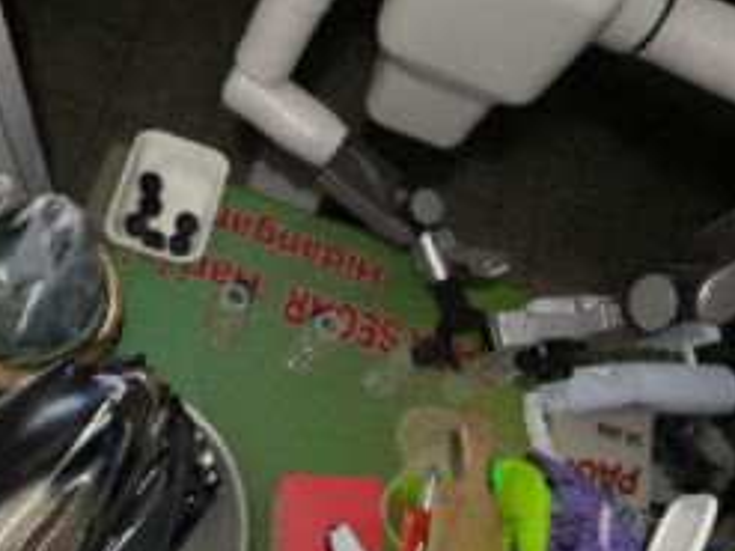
width across the white tray:
16.1 centimetres
the white tray camera range:
108.2 centimetres
lens-to-clear plastic bottle @ <498, 367> distance:
92.9 centimetres
